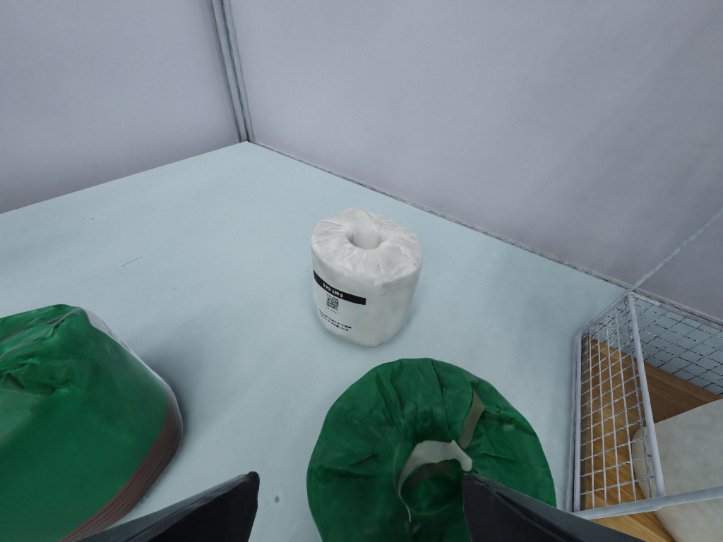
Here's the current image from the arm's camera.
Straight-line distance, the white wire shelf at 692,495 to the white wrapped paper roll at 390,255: 21.6 centimeters.
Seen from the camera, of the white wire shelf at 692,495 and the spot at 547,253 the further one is the spot at 547,253.
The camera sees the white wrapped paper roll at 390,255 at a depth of 24.0 centimeters.
